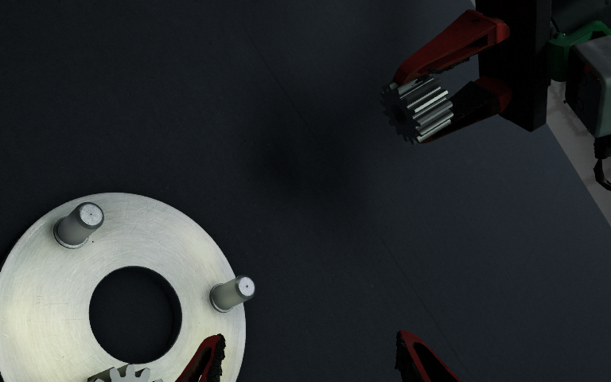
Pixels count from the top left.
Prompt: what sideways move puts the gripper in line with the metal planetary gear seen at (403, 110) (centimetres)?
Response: right: 5.7 cm

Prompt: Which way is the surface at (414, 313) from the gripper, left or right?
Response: right

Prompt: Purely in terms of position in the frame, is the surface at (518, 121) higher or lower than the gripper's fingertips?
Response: higher

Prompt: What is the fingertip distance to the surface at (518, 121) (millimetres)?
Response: 252 mm

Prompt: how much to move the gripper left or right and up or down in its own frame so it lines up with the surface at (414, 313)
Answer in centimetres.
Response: right: 8.9 cm; down: 9.8 cm

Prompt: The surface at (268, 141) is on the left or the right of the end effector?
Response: left

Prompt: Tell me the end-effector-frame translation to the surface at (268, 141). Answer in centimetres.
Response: left: 3.1 cm; up: 4.6 cm; forward: 22.8 cm

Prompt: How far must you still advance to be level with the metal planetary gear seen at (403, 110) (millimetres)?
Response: 143 mm

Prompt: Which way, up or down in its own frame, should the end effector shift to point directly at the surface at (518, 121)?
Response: up

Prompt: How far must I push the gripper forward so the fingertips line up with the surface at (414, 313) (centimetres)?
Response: 23.3 cm

